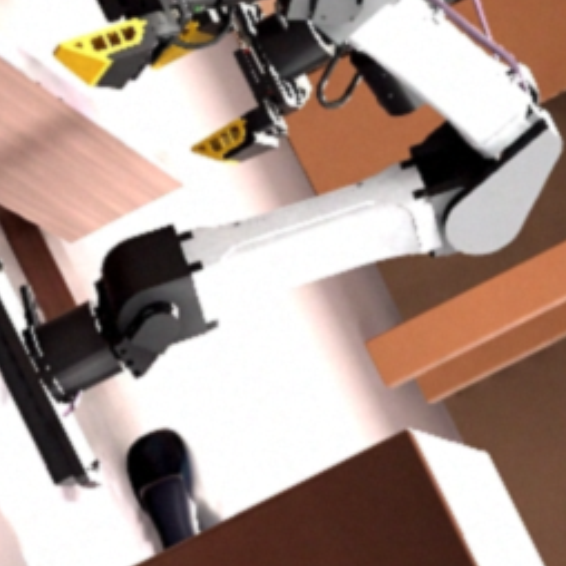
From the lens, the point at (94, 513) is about 3.57 meters away.
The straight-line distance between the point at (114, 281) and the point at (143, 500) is 0.36 meters.
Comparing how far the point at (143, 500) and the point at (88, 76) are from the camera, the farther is the point at (143, 500).
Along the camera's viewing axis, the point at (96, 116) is 3.57 meters out.
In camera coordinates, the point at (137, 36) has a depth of 3.20 meters.
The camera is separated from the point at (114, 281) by 3.47 meters.
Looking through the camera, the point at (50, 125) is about 3.48 meters away.
